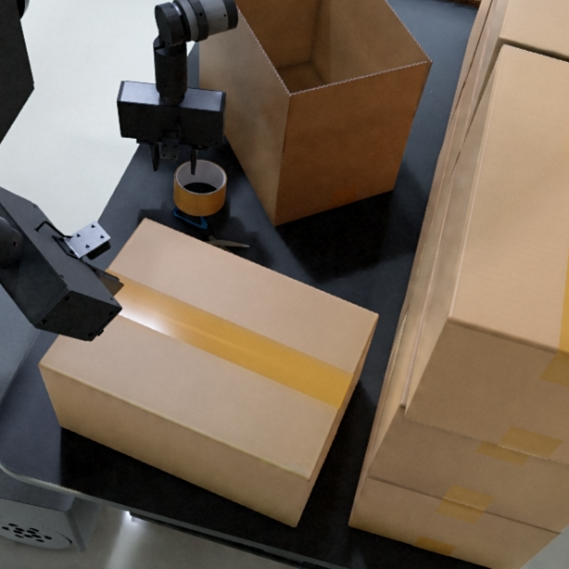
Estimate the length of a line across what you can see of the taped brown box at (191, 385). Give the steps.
Actual size ≈ 30.5 cm
Endpoints: (157, 467), (246, 259)
Apparent size = √((246 - 157)² + (467 - 259)²) = 226 px
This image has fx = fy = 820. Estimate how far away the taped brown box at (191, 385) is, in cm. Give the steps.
Distance from the camera = focal length × actual size / apparent size = 820 × 30.5 / 226 = 110.7 cm
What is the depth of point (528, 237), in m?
0.728
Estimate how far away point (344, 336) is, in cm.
108.9
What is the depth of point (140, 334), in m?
1.043
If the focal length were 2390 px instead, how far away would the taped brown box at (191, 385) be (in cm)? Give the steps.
Distance from the camera = focal length × actual size / apparent size = 2390 × 30.5 / 226 = 322.5 cm
